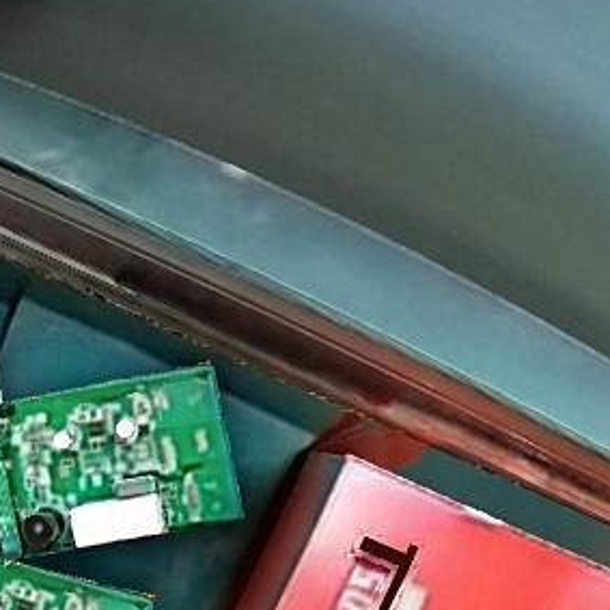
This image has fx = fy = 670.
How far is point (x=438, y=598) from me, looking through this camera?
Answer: I'd say 0.173 m.
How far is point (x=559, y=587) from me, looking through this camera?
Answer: I'd say 0.178 m.
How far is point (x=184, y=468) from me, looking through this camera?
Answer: I'd say 0.229 m.
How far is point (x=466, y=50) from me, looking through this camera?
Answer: I'd say 0.241 m.
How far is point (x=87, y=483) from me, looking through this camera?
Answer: I'd say 0.223 m.
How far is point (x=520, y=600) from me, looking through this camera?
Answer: I'd say 0.176 m.
